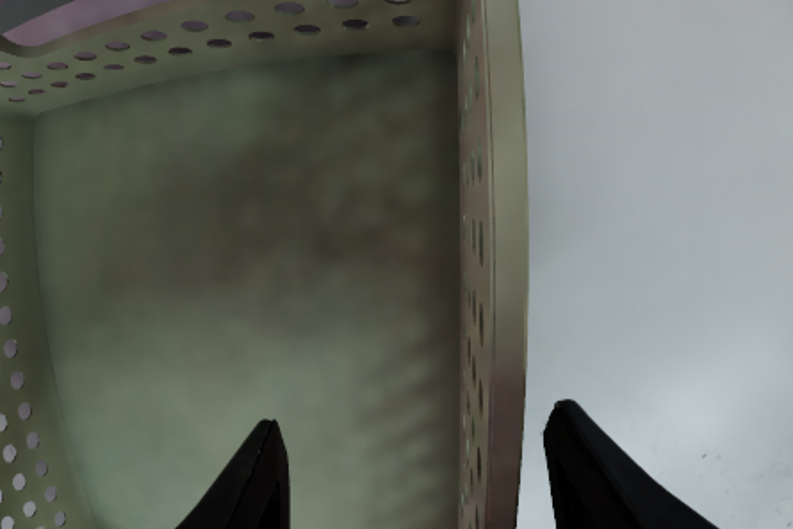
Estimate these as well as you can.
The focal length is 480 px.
how much do we shift the wrist sideways to center the fingers on the green basket @ (154, 186)
A rough figure will do.
left: 9 cm

distance from fingertips to the surface at (84, 166)? A rough figure will do.
17 cm

if the hand moves 4.2 cm straight ahead, does it still fall short of the surface at (211, 307)
yes

Is the surface at (211, 307) sitting left or right of the fingertips?
left

depth from camera for the green basket @ (154, 186)
A rough figure will do.
16 cm

